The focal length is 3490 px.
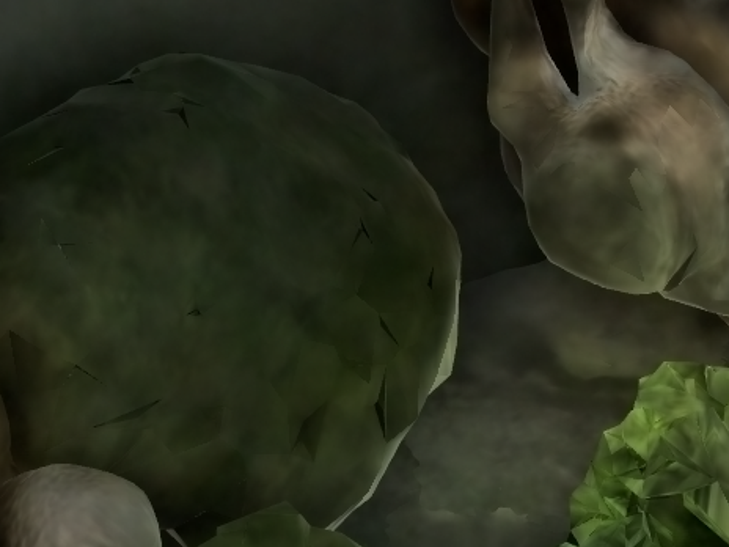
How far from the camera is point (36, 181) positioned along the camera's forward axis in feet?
1.170

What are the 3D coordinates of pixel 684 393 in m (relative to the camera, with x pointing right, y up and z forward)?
(0.033, -0.012, 0.357)

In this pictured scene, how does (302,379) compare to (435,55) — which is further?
(435,55)

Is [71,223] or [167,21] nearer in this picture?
[71,223]

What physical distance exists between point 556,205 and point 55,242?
0.184ft

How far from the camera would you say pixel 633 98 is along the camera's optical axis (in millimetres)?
378

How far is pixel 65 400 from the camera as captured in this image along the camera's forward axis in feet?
1.145

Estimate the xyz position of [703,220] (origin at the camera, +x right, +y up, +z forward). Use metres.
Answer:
(0.036, 0.006, 0.377)

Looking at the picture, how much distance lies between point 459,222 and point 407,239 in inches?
2.04

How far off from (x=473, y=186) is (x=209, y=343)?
0.077m

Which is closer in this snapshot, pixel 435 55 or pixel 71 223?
pixel 71 223

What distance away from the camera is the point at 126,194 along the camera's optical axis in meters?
0.354

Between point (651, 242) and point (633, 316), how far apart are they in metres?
0.040

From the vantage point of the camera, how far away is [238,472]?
1.173 ft

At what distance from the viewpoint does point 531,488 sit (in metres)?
0.397

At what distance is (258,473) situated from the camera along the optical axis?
35.8 cm

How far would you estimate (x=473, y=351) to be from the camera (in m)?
0.412
